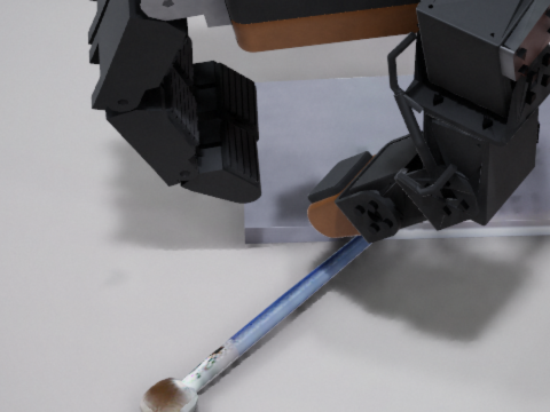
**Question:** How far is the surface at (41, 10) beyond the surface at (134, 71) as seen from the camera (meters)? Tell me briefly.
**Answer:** 0.245 m, approximately.

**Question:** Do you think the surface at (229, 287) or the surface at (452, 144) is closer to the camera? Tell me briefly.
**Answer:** The surface at (452, 144), it seems.

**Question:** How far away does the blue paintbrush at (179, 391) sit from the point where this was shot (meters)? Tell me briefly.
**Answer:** 0.785 m or so.

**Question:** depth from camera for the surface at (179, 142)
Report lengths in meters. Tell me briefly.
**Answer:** Depth: 0.784 m.

